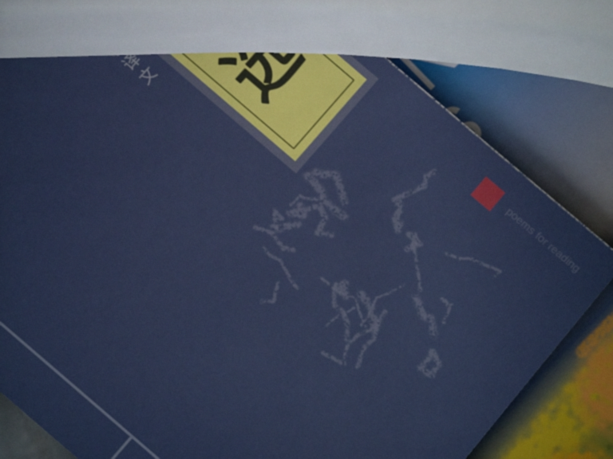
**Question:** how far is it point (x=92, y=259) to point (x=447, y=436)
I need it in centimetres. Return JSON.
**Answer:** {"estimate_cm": 9.6}

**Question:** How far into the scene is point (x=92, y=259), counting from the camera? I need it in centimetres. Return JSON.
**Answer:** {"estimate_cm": 37.5}

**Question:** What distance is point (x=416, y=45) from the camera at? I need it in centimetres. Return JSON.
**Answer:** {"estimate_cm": 14.6}

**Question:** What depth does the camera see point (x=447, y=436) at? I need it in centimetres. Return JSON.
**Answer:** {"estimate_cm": 37.8}

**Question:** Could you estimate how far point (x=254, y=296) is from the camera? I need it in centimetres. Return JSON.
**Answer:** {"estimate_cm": 37.8}

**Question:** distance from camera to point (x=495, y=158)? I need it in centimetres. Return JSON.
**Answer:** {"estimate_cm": 39.0}

